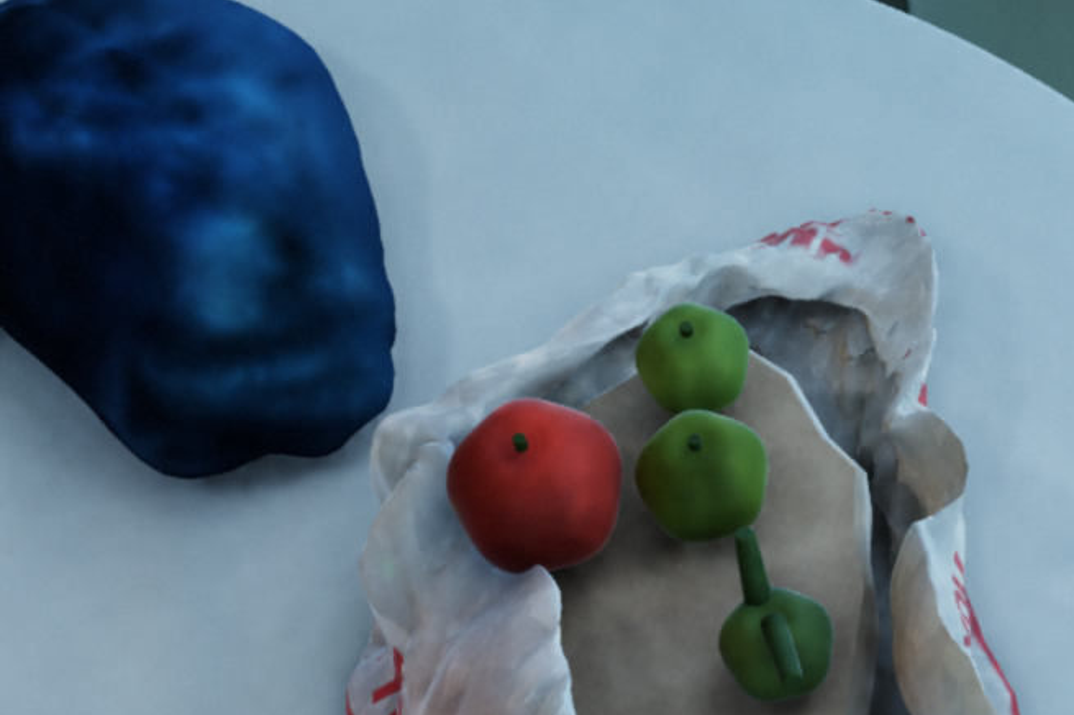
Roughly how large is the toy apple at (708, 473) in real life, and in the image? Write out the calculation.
Actual span ~ 5.0 cm
Endpoints: (658, 524), (752, 430)
Apparent span = sqrt((752 - 658)**2 + (524 - 430)**2) = 133 px
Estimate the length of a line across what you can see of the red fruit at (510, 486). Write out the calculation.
Actual span ~ 6.5 cm
Endpoints: (445, 486), (621, 486)
Apparent span = 621 - 445 = 176 px
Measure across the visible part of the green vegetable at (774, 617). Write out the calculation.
Actual span ~ 3.7 cm
Endpoints: (733, 611), (832, 626)
Apparent span = sqrt((832 - 733)**2 + (626 - 611)**2) = 100 px
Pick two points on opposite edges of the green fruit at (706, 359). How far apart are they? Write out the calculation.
Actual span ~ 4.4 cm
Endpoints: (634, 359), (749, 359)
Apparent span = 749 - 634 = 115 px
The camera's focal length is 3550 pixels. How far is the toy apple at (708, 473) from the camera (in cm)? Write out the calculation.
Depth = focal length * actual span / apparent span = 3550 * 5.0 / 133 = 133.5 cm
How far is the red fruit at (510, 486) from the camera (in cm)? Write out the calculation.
Depth = focal length * actual span / apparent span = 3550 * 6.5 / 176 = 131.1 cm
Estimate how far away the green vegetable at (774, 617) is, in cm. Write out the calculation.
Depth = focal length * actual span / apparent span = 3550 * 3.7 / 100 = 131.3 cm
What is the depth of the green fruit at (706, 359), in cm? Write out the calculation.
Depth = focal length * actual span / apparent span = 3550 * 4.4 / 115 = 135.8 cm
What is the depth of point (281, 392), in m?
1.439
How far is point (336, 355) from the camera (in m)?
1.437
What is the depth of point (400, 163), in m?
1.552
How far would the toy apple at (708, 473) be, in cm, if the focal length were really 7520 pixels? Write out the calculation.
Depth = focal length * actual span / apparent span = 7520 * 5.0 / 133 = 282.7 cm
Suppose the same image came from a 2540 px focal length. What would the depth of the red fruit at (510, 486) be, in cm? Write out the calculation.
Depth = focal length * actual span / apparent span = 2540 * 6.5 / 176 = 93.8 cm
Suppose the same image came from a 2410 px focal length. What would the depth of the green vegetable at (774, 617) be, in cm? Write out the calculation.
Depth = focal length * actual span / apparent span = 2410 * 3.7 / 100 = 89.2 cm
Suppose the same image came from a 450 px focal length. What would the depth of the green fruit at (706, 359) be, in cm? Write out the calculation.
Depth = focal length * actual span / apparent span = 450 * 4.4 / 115 = 17.2 cm
